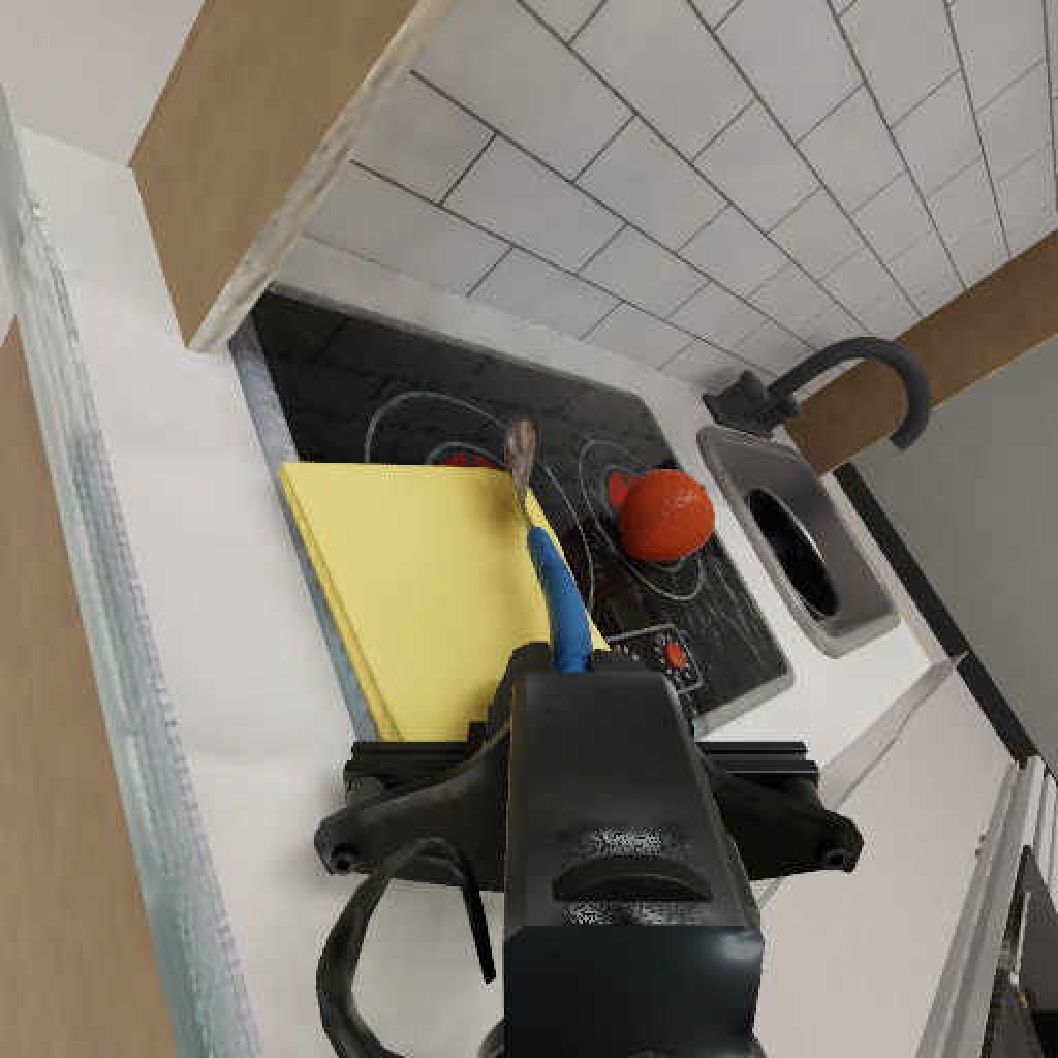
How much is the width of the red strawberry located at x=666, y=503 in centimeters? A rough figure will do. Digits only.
4
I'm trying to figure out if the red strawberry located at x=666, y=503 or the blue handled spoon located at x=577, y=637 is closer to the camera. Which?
blue handled spoon
